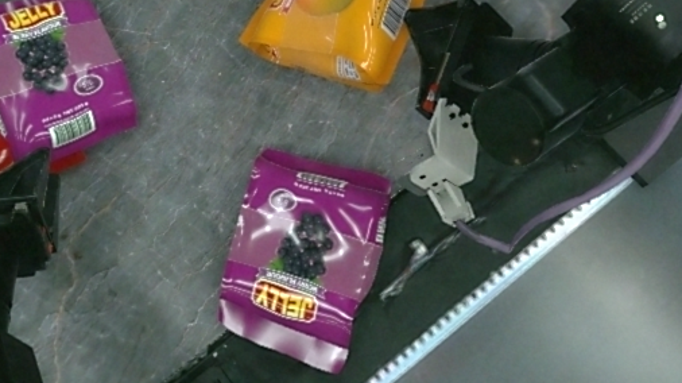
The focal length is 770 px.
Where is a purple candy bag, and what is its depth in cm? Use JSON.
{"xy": [286, 223], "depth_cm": 73.1}
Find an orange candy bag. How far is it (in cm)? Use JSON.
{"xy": [321, 6], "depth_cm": 70.8}
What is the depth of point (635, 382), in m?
0.705
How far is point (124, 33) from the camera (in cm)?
86.0
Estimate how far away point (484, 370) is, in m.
0.727
